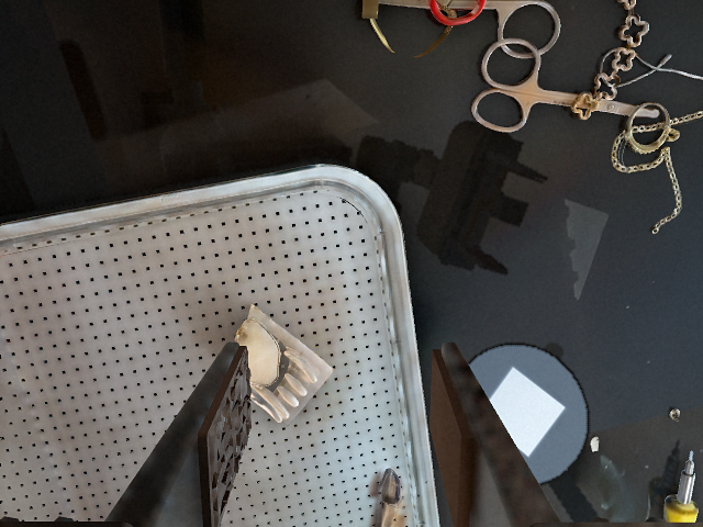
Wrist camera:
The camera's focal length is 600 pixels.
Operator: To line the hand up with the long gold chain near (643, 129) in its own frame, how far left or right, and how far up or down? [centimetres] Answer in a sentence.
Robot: To center the long gold chain near (643, 129) on the tool axis, the gripper moves 14.1 centimetres to the right and 6.7 centimetres up.
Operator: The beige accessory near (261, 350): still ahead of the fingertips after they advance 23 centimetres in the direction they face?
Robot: No.
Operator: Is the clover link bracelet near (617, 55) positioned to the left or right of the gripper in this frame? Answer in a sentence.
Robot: The lateral correction needed for the clover link bracelet near (617, 55) is to the right.
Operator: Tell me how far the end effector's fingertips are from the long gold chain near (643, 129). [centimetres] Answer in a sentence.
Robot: From the fingertips, the distance to the long gold chain near (643, 129) comes to 20.8 centimetres.
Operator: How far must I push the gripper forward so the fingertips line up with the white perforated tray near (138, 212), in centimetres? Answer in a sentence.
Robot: Measured along the approach axis, the fingertips are short of the white perforated tray near (138, 212) by 10.3 centimetres.
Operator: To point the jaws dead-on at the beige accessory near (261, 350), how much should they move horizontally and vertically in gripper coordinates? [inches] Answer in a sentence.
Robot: The alignment correction needed for the beige accessory near (261, 350) in the tool frame is 1.5 inches to the left and 1.3 inches down.
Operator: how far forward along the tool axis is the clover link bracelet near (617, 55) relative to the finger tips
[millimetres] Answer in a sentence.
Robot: Along where the gripper points, the separation between its tips and the clover link bracelet near (617, 55) is 137 millimetres.
